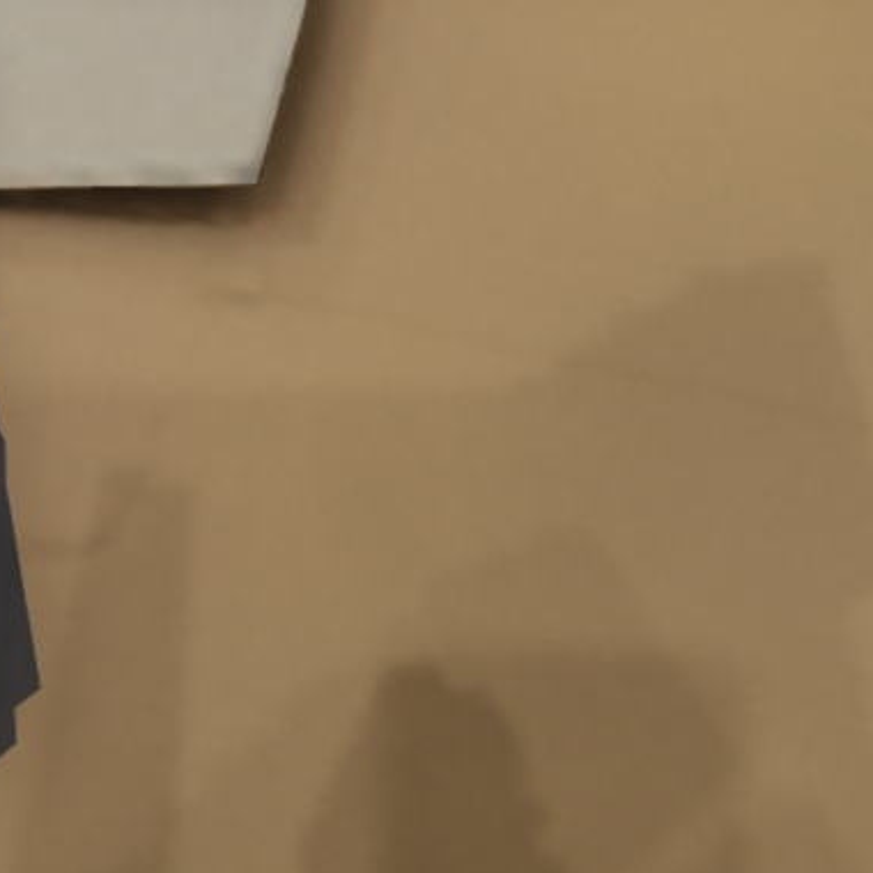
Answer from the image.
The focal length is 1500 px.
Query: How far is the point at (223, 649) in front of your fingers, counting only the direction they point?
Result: 0.030 meters ahead.
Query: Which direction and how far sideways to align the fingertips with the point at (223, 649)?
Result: Roughly 0.030 meters to the left for the point at (223, 649).
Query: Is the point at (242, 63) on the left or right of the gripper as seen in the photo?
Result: Hmm, left.
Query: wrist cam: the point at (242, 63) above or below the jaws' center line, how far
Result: Shift 0.016 meters up to line up.
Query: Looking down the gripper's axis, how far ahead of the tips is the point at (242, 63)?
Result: About 0.052 meters, forward only.
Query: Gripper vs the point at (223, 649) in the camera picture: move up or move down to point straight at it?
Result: Head down to aim at the point at (223, 649).
